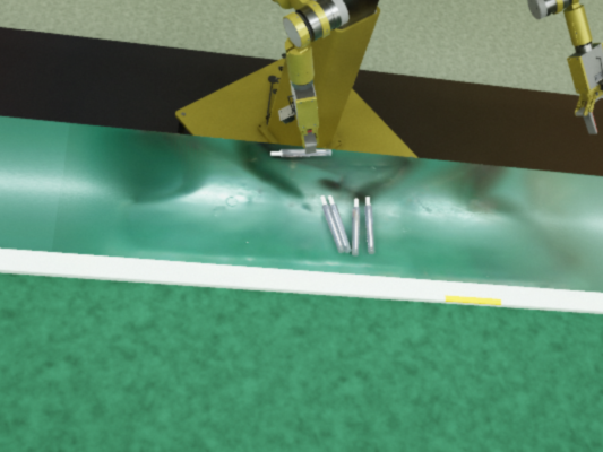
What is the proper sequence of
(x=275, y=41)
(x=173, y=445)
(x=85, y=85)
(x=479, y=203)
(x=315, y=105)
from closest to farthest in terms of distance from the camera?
(x=173, y=445), (x=315, y=105), (x=479, y=203), (x=85, y=85), (x=275, y=41)

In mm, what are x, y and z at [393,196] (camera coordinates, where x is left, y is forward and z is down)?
(-197, 1968, -64)

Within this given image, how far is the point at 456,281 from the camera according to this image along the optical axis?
6.185 feet

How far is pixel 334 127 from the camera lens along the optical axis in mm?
2499

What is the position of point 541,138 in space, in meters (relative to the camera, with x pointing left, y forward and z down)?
(-0.823, 3.137, -0.301)

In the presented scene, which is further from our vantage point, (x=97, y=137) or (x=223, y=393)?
(x=97, y=137)

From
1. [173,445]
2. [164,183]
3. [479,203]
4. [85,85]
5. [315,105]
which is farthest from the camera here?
[85,85]

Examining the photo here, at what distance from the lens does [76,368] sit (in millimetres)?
1641

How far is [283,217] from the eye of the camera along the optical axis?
6.187ft

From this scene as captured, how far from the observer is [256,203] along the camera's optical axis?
1890mm

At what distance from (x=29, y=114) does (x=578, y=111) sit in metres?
1.596

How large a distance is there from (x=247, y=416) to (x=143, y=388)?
19.2 cm

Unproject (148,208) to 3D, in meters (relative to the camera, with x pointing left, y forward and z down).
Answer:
(0.304, 1.836, -0.035)

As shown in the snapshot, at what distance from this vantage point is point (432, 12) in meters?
3.361

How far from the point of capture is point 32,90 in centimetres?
283.2

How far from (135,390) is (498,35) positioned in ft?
7.339

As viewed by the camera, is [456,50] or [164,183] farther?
[456,50]

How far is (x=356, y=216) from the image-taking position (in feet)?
6.253

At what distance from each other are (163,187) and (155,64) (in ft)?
3.966

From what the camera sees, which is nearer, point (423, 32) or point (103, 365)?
point (103, 365)

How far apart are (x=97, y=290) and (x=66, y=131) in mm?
370

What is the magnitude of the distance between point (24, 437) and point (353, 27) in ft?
3.757

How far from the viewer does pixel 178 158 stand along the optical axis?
1.911 metres
